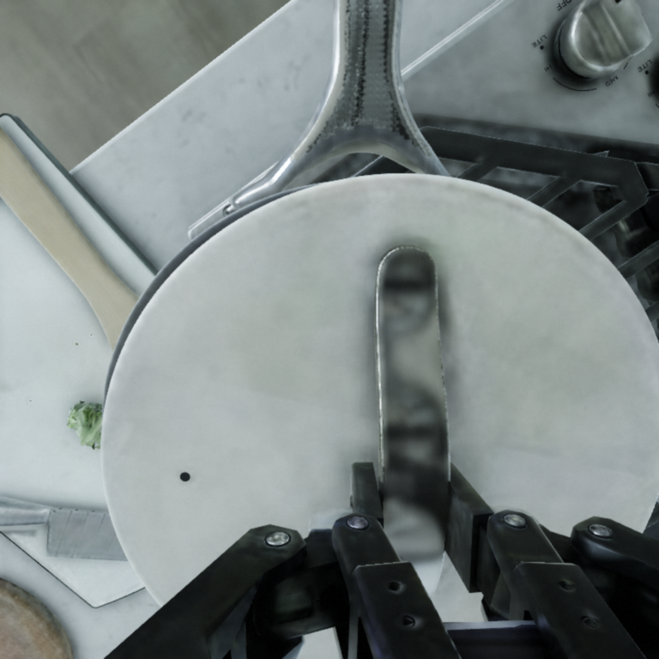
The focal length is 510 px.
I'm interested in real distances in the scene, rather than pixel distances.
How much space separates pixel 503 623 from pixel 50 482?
35.8 cm

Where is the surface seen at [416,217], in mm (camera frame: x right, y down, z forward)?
(27, -34, 157)

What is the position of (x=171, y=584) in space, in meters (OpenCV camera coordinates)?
(-0.058, 0.093, 0.185)

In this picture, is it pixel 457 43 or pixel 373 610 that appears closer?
pixel 373 610

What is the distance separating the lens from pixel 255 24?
113.4cm

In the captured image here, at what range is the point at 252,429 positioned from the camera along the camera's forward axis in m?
0.171

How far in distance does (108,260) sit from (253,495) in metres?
0.212

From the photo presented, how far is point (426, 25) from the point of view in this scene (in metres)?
0.311

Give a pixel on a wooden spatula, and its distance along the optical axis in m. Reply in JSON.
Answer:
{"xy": [46, 212], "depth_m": 0.306}

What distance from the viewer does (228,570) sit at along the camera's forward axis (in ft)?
0.336

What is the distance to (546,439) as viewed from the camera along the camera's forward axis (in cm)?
17.8

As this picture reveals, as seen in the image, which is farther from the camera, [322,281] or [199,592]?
[322,281]

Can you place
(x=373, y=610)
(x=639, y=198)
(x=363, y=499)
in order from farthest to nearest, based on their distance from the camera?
1. (x=639, y=198)
2. (x=363, y=499)
3. (x=373, y=610)

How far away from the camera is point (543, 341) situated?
169 millimetres

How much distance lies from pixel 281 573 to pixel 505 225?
11.8cm

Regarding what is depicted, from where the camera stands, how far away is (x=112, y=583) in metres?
0.387

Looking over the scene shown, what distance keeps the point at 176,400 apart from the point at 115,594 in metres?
0.308

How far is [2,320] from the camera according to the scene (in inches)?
12.92
